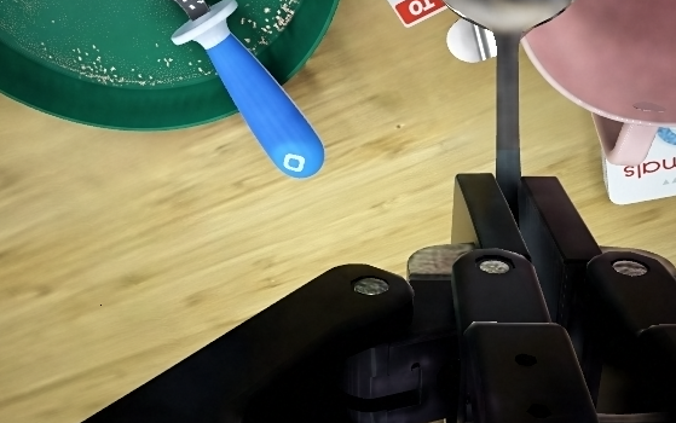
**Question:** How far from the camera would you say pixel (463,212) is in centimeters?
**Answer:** 15.6

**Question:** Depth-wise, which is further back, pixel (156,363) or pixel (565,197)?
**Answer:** pixel (156,363)

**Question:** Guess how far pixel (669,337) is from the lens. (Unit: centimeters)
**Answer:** 10.0

